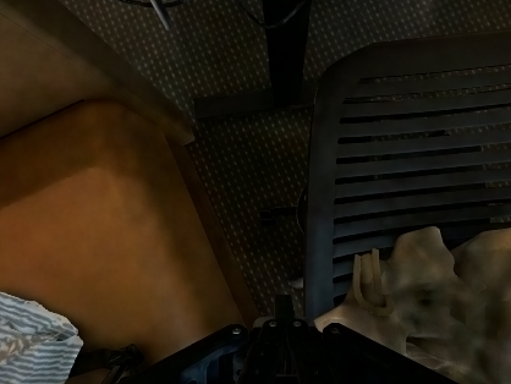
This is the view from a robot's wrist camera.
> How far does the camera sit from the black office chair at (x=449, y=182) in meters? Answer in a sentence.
It's about 0.314 metres away.
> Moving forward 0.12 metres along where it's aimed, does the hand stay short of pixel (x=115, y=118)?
yep
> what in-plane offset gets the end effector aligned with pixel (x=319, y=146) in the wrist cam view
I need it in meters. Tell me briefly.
0.047 metres right and 0.142 metres up, then it's aligned.
